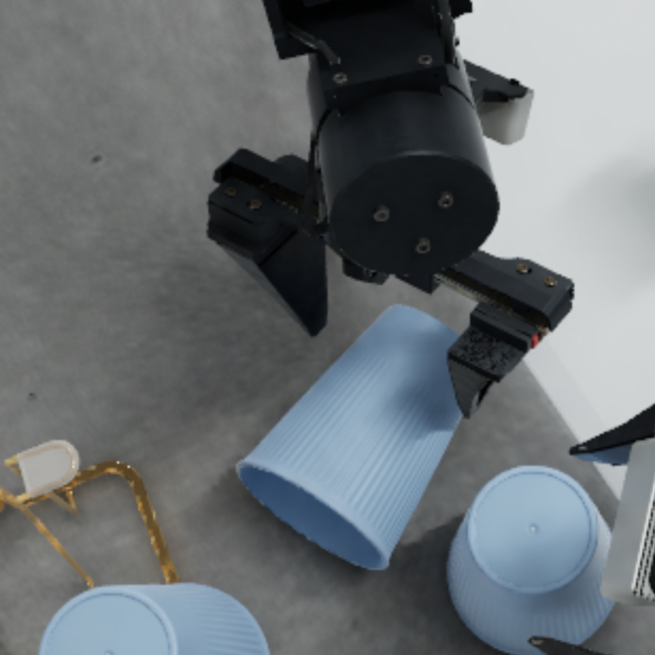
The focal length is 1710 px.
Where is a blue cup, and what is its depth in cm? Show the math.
Location: (383, 449)
Edges: (319, 379), (427, 482)
Span in the image = sqrt((427 - 319)**2 + (482 - 379)**2) = 149 px
True span ~ 7.0 cm
Distance from the camera = focal length * true span / span in the image = 1710 * 7.0 / 149 = 80.3 cm
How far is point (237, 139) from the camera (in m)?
0.888
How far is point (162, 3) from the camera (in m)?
0.908
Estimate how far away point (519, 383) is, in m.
0.857
